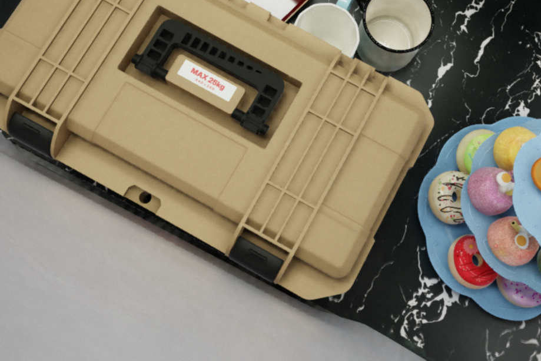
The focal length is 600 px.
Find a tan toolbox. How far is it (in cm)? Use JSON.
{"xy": [209, 145], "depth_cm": 58.9}
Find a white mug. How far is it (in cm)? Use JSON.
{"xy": [387, 11], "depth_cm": 82.8}
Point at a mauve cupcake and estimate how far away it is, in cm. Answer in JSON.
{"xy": [483, 183], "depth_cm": 67.8}
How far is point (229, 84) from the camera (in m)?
0.600
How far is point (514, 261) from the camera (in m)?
0.669
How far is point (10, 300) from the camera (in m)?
0.215
